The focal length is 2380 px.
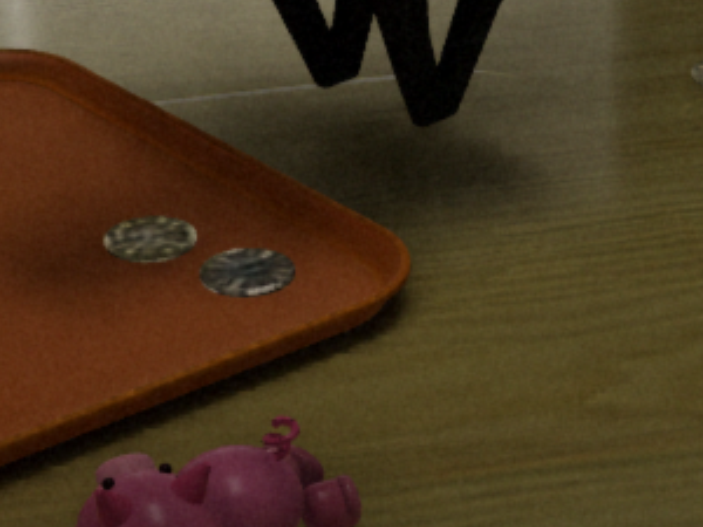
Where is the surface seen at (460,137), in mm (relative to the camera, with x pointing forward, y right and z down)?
(708, 32, -38)

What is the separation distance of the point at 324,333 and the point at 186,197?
9.3 centimetres

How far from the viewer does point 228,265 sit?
2.056ft

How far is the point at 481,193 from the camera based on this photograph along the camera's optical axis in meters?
0.673

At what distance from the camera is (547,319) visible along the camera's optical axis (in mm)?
606

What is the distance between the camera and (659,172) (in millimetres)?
683

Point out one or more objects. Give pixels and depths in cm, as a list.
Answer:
- pink pig toy (268, 486): 49.8 cm

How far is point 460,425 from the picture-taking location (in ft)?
1.838

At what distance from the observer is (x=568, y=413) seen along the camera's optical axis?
1.850 feet

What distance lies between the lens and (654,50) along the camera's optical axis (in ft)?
2.511

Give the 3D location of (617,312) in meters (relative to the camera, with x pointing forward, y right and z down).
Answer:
(0.608, 0.068, 0.013)

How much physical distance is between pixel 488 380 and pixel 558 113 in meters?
0.164

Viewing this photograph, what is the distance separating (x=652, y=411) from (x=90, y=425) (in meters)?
0.133

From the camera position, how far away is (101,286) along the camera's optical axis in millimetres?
622
